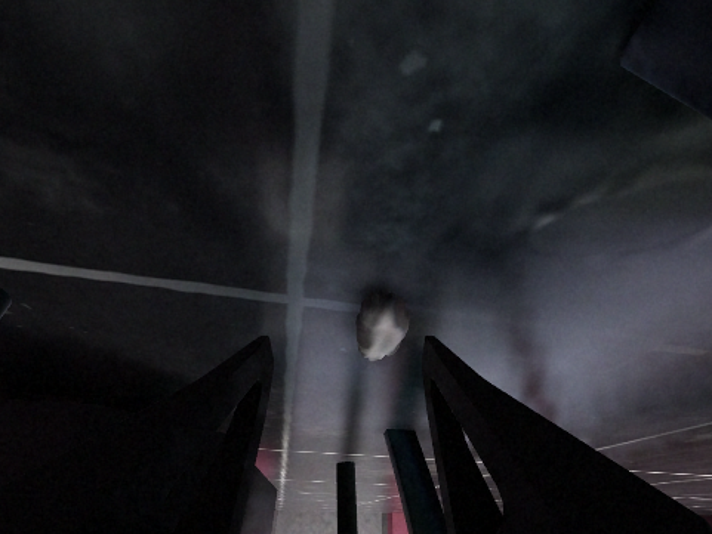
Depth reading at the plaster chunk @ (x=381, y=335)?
approximately 15.7 centimetres

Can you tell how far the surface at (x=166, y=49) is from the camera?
approximately 7.9 centimetres

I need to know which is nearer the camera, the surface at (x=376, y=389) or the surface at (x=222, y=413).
the surface at (x=222, y=413)

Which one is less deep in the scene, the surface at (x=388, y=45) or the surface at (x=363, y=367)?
the surface at (x=388, y=45)

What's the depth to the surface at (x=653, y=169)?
approximately 9.6 centimetres

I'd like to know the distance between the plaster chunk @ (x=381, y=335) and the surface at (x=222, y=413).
approximately 9.4 centimetres

